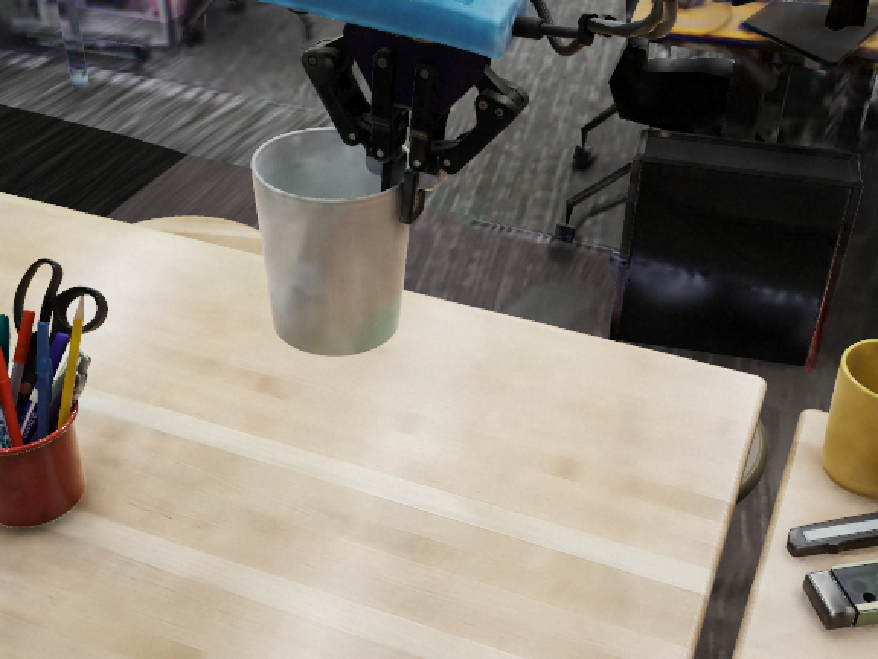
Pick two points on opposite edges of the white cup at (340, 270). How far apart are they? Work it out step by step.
Physical span ≈ 14.6 cm
Opposite edges: (320, 128), (352, 355)
Apparent span = √((352 − 320)² + (355 − 128)²) = 229 px
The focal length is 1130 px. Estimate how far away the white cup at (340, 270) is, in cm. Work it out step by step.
Depth = focal length × physical span / apparent span = 1130 × 14.6 / 229 = 72.0 cm
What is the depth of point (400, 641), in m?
0.78
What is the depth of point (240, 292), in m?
1.13
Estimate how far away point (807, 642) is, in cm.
78.4
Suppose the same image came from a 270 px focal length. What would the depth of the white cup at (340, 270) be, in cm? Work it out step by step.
Depth = focal length × physical span / apparent span = 270 × 14.6 / 229 = 17.2 cm
